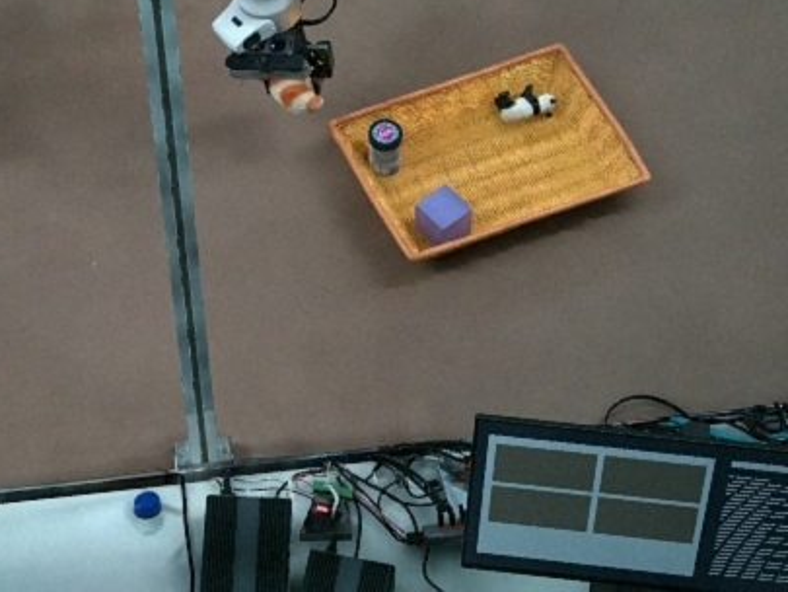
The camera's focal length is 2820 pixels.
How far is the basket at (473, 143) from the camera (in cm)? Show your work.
Actual size ≈ 39.6 cm
Opposite edges: (368, 194), (608, 109)
Size in the image = √((608 − 368)² + (194 − 109)²) = 255 px
Distance from the camera = focal length × actual size / size in the image = 2820 × 39.6 / 255 = 437.9 cm
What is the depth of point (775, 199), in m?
4.246
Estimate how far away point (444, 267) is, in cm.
420.3
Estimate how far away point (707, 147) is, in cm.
431.2
